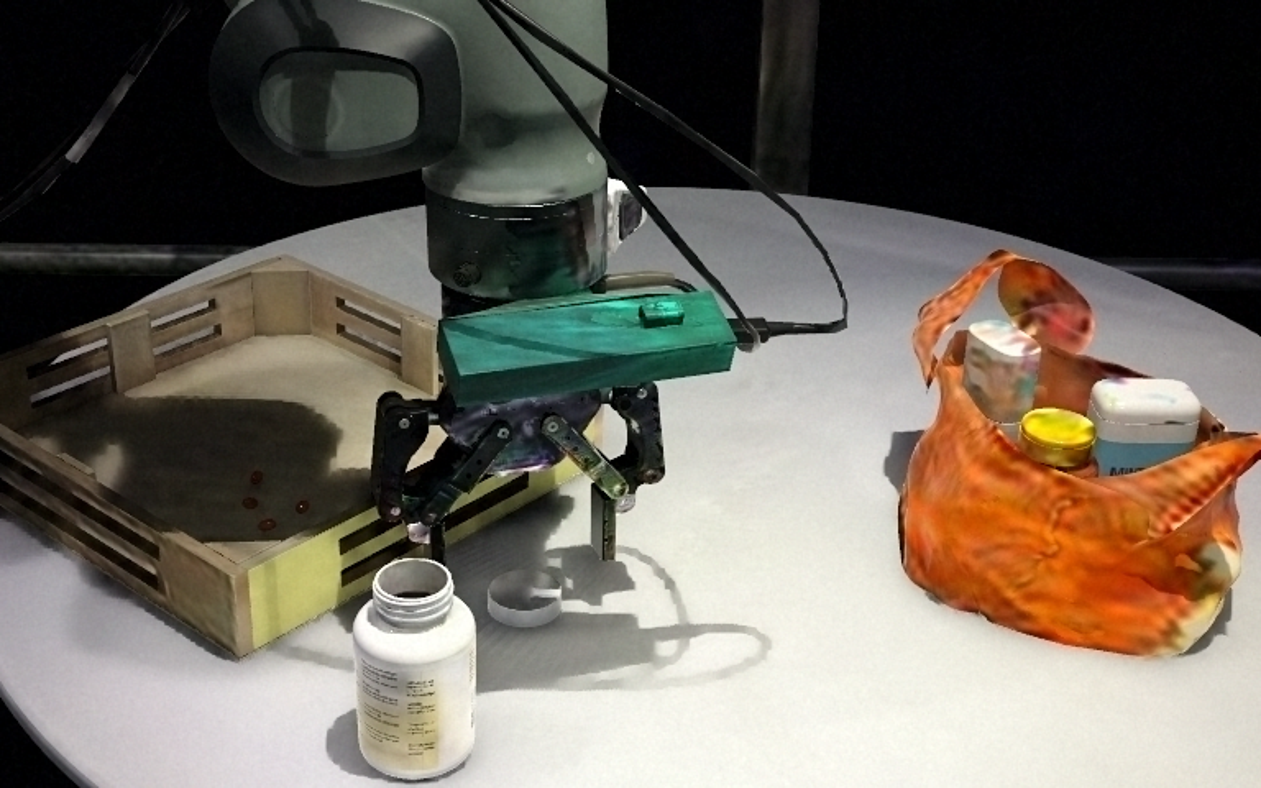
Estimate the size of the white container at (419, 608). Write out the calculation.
Real span ≈ 10.3 cm
Edge pixels: (414, 558), (414, 779)
Apparent span = 779 - 558 = 221 px
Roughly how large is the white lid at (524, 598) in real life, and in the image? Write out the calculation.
Real span ≈ 3.9 cm
Edge pixels: (488, 598), (561, 598)
Apparent span = 561 - 488 = 73 px
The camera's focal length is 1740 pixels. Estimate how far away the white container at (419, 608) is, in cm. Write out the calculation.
Depth = focal length * real span / apparent span = 1740 * 10.3 / 221 = 81.1 cm
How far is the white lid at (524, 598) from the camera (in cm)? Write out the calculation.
Depth = focal length * real span / apparent span = 1740 * 3.9 / 73 = 93.0 cm
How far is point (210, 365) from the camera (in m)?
1.173
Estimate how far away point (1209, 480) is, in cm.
87.0
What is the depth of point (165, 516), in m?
1.003
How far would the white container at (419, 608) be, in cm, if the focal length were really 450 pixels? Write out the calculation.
Depth = focal length * real span / apparent span = 450 * 10.3 / 221 = 21.0 cm
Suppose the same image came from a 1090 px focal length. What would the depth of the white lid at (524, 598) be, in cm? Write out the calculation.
Depth = focal length * real span / apparent span = 1090 * 3.9 / 73 = 58.2 cm
